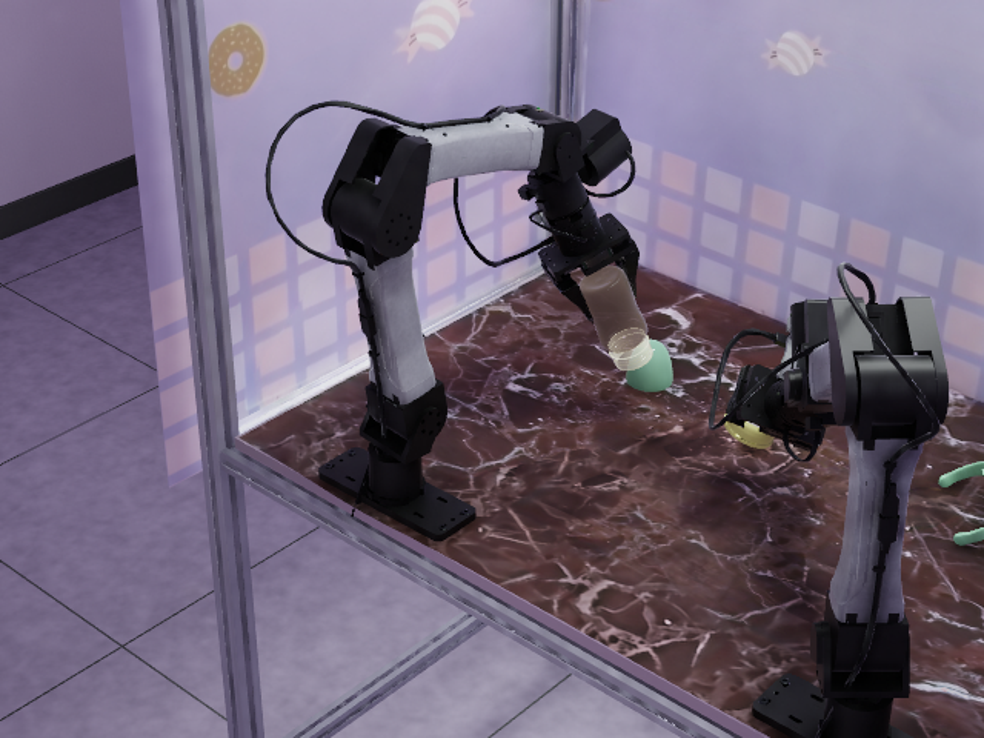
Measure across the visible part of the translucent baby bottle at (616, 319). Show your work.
Real span ≈ 5.8 cm
Edge pixels: (595, 328), (639, 310)
Apparent span = √((639 - 595)² + (328 - 310)²) = 48 px
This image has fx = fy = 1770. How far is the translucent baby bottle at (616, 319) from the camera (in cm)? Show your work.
Depth = focal length · real span / apparent span = 1770 · 5.8 / 48 = 213.9 cm
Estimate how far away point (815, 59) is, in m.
2.255
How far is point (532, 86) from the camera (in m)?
2.494
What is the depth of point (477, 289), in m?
2.585
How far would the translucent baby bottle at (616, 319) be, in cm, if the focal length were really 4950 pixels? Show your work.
Depth = focal length · real span / apparent span = 4950 · 5.8 / 48 = 598.1 cm
